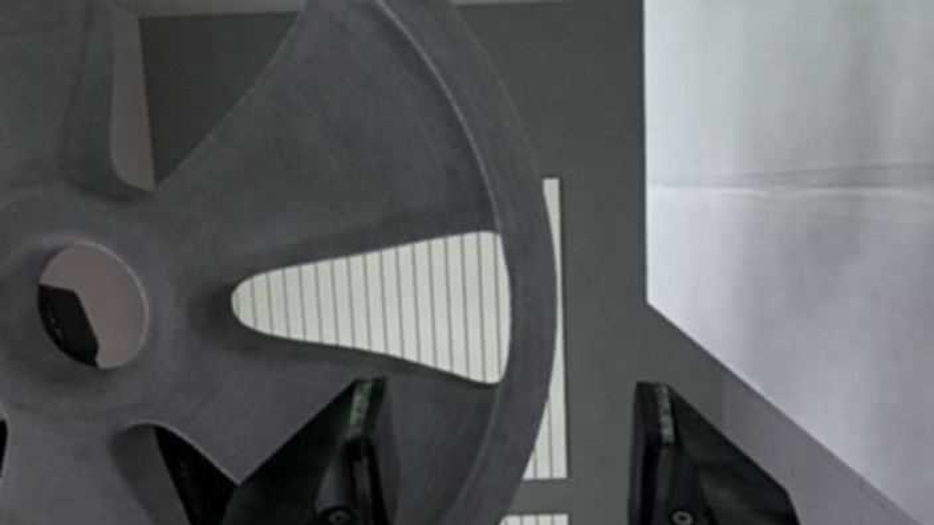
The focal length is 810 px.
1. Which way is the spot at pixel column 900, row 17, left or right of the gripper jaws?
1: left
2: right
2: right
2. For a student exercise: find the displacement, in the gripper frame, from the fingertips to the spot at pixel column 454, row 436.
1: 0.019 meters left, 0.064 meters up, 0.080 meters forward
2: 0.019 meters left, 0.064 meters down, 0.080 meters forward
2: 0.019 meters left, 0.064 meters down, 0.080 meters forward
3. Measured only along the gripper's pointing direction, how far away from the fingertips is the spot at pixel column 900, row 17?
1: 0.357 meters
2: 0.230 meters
2: 0.230 meters
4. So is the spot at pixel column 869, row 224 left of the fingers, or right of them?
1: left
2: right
2: right
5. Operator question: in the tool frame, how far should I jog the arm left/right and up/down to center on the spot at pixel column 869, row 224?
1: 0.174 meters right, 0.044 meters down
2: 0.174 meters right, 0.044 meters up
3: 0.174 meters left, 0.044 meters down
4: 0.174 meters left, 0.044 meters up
1: 0.174 meters right, 0.044 meters down
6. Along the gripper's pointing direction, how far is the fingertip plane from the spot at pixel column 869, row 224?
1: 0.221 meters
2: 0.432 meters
1: 0.221 meters
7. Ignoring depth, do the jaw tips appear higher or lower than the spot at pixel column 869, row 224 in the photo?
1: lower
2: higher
1: lower
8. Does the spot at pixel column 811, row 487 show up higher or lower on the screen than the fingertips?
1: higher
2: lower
2: lower
